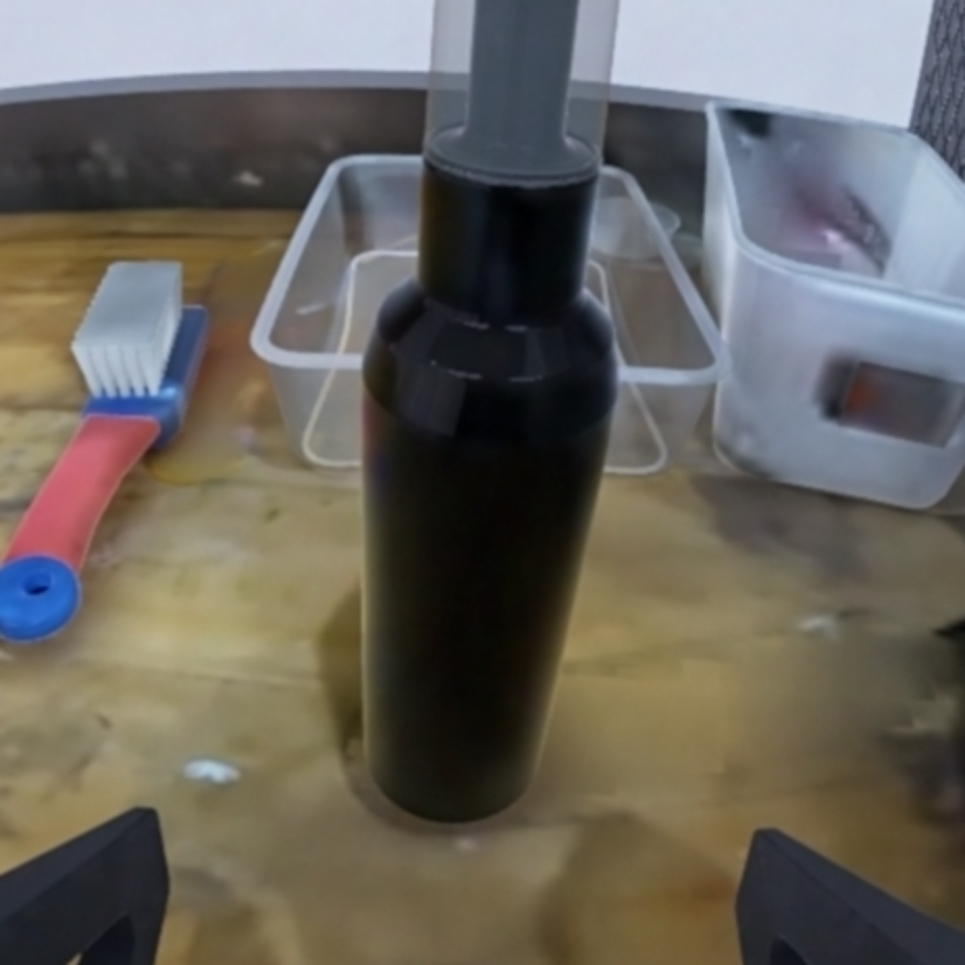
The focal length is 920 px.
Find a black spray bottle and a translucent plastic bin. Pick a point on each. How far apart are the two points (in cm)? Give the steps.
Black spray bottle: pixel (437, 452), depth ≈ 11.5 cm
Translucent plastic bin: pixel (851, 277), depth ≈ 19.9 cm
Gap across the image ≈ 10.9 cm
Depth gap = 19.9 - 11.5 = 8.4 cm
Straight-line distance = √(gap across the image² + depth gap²) = √(10.9² + 8.4²) = 13.8 cm
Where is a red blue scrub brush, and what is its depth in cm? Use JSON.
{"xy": [140, 300], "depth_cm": 27.4}
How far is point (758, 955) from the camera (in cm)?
10.1
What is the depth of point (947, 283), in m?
0.27
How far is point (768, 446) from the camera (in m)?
0.25
